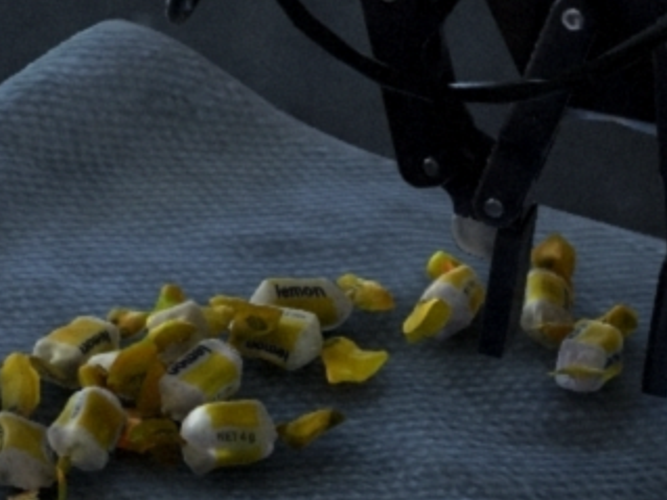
depth to the sweet at (599, 350)	87.2 centimetres
depth of the spot at (544, 425)	86.4 centimetres
shallower of the spot at (231, 147) and the spot at (458, 124)	the spot at (458, 124)
viewer distance to the spot at (636, 86)	81.7 centimetres
